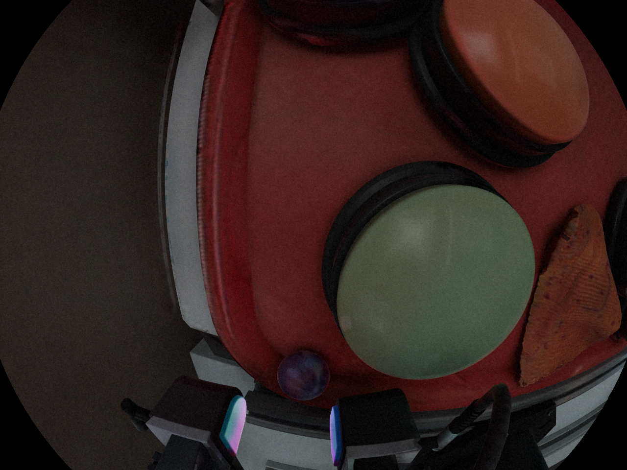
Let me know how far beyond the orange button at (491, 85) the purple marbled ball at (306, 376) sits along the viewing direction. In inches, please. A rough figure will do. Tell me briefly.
Depth difference is 2 in.

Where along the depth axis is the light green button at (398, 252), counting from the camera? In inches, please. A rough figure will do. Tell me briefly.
That's 2 in.

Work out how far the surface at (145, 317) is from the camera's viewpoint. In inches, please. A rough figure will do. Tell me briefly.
5 in, roughly.

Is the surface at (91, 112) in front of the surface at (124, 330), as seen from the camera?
Yes.

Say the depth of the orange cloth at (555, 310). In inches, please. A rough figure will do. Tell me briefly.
It's 3 in away.

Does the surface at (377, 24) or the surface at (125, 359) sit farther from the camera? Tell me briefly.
That's the surface at (125, 359).

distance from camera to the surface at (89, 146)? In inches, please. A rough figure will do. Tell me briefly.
The camera is 3 in from the surface at (89, 146).

